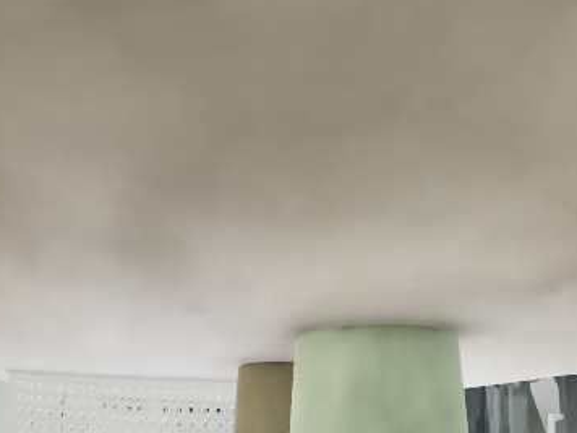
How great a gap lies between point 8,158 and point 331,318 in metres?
0.124

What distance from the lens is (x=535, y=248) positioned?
0.099 m

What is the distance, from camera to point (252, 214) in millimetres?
88

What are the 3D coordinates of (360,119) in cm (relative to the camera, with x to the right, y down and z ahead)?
(0.8, -1.1, 6.0)

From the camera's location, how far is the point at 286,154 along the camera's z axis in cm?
6.9

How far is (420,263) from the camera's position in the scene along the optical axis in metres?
0.111

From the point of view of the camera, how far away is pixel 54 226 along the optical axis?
0.311 ft

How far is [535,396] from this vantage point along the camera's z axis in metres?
1.317

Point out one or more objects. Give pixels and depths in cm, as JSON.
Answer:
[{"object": "white plastic basket", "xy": [179, 396], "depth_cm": 61.3}]

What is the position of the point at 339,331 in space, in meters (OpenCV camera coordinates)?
(0.018, 0.040, 0.180)

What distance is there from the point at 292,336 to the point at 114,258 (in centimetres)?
11.1

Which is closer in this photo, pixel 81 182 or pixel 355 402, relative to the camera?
pixel 81 182

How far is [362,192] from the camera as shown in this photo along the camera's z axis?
0.258ft

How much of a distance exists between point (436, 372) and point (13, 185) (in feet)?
0.484

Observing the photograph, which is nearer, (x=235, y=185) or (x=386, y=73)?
(x=386, y=73)

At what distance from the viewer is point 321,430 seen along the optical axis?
169mm

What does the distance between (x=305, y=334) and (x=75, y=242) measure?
11.0 cm

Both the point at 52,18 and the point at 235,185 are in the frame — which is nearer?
the point at 52,18
